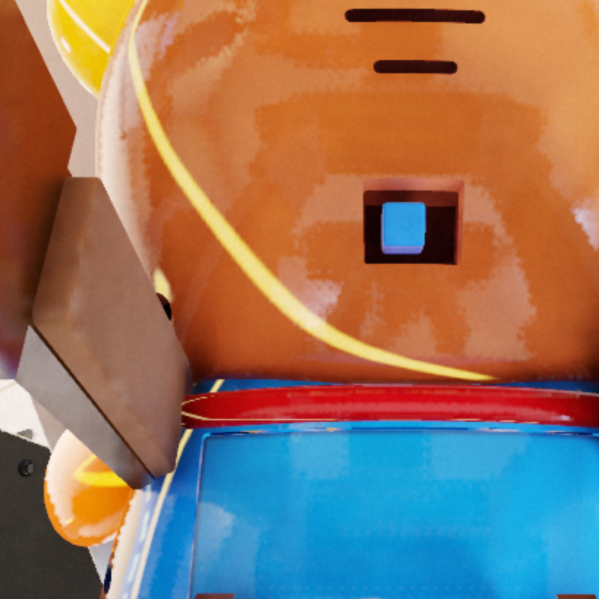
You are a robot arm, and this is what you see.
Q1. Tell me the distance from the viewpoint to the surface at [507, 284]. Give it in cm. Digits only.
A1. 9.7

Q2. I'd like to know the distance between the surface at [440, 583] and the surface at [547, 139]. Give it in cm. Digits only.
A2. 5.1

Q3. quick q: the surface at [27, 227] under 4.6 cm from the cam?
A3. no

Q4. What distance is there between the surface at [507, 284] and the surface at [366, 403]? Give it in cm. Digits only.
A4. 2.2

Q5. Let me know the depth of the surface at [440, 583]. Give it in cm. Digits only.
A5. 9.1

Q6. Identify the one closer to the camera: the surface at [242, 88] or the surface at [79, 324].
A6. surface at [79, 324]

